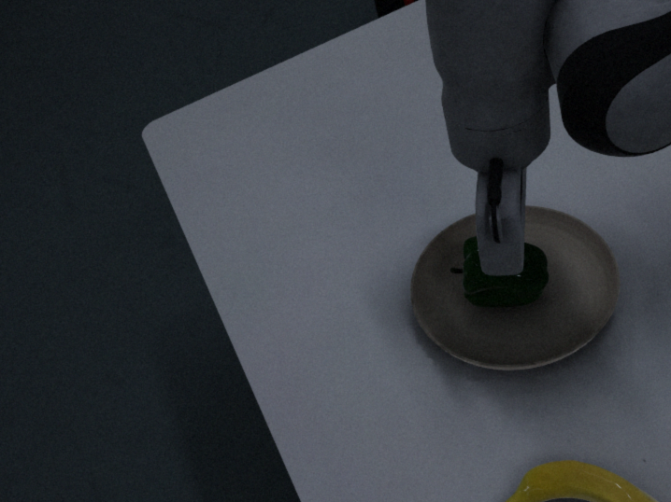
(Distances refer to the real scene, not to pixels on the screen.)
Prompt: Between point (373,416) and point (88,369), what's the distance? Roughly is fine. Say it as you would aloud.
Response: one hundred forty-two centimetres

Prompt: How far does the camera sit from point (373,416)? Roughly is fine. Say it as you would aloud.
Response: seventy-four centimetres

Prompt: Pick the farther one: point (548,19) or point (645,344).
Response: point (645,344)

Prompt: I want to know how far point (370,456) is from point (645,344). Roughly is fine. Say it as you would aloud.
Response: thirty centimetres

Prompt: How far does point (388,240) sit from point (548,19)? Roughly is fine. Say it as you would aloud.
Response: forty-one centimetres

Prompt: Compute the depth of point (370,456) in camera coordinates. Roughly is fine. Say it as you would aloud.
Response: seventy-one centimetres

